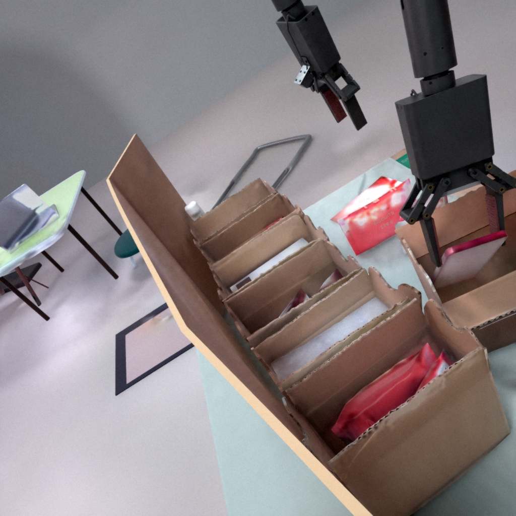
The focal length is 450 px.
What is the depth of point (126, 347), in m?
2.126
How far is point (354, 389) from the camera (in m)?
0.598
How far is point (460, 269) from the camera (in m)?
0.642
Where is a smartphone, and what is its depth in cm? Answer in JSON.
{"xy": [460, 261], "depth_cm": 60.3}
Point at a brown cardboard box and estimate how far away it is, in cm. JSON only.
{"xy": [262, 219], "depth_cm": 96.8}
